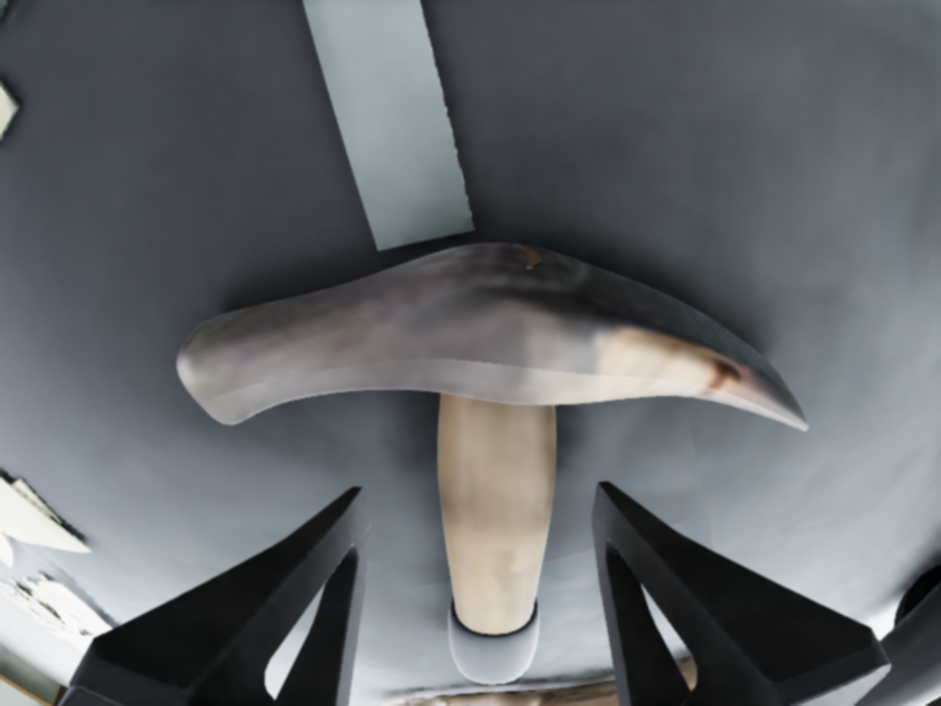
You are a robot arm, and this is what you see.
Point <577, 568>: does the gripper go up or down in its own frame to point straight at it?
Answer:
down
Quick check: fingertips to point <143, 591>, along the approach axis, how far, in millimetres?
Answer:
33mm
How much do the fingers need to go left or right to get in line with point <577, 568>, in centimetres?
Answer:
right: 3.5cm
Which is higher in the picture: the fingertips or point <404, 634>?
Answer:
the fingertips
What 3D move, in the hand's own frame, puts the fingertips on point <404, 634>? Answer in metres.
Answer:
left: 0.034m, down: 0.119m, forward: 0.032m
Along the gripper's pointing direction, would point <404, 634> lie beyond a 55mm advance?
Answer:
no
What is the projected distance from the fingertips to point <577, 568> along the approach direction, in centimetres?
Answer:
2.1cm
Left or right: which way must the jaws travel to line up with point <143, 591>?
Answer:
left
